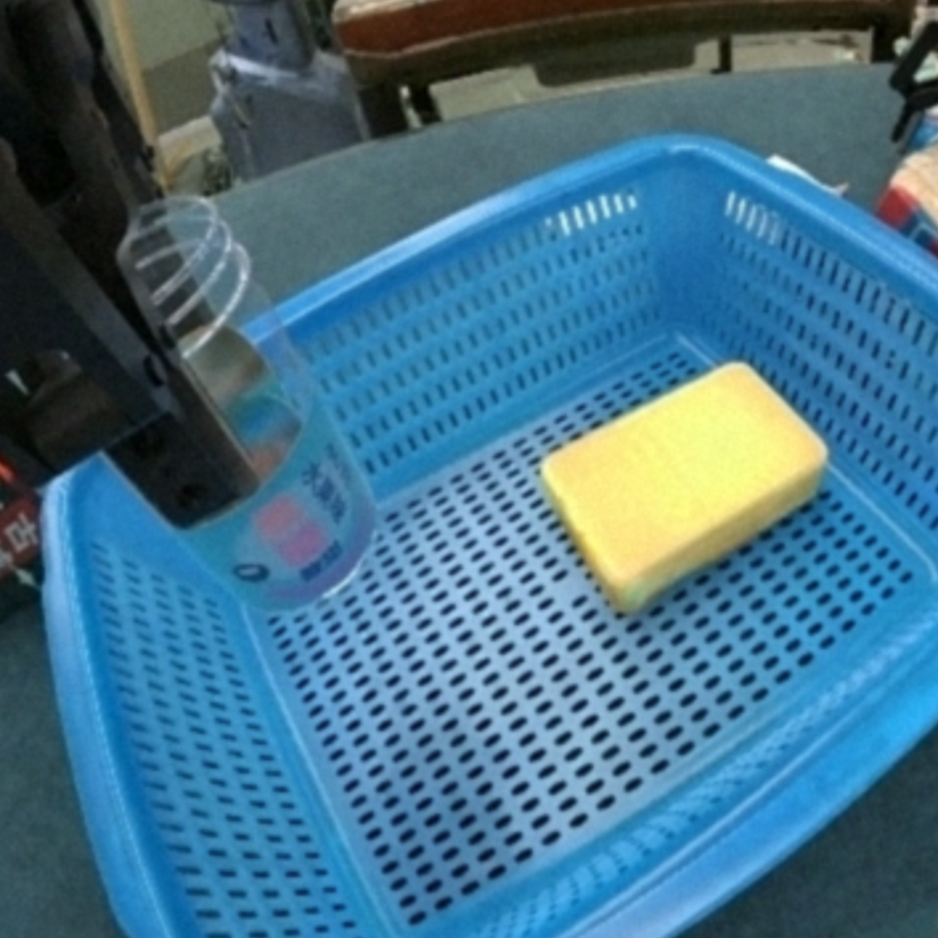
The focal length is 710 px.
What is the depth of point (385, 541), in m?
0.32
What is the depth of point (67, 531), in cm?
22.1
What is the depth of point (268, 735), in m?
0.26
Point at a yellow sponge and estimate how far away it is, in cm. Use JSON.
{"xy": [753, 462], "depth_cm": 28.1}
